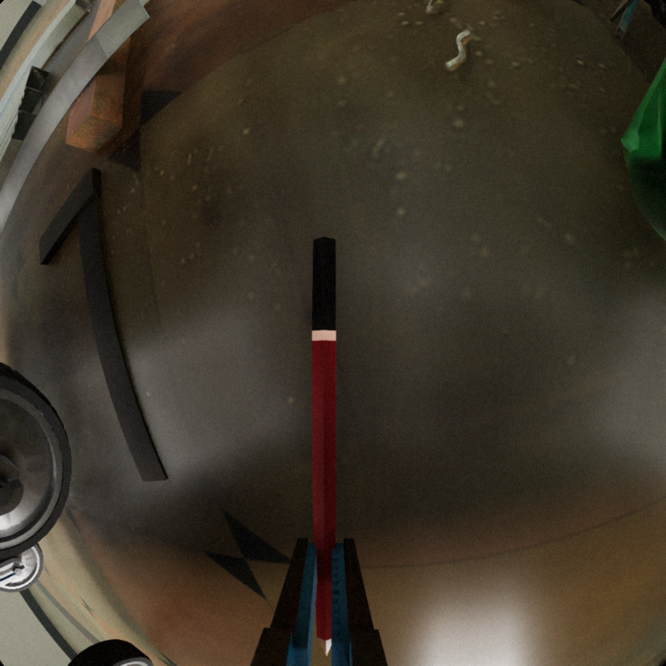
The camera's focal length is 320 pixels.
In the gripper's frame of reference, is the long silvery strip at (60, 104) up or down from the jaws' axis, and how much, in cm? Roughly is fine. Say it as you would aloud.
up: twenty-nine centimetres
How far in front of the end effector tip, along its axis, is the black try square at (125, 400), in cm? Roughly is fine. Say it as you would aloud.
nine centimetres
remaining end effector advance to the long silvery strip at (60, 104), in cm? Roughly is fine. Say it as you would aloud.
four centimetres
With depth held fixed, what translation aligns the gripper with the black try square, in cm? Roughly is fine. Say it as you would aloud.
left: fourteen centimetres and up: four centimetres
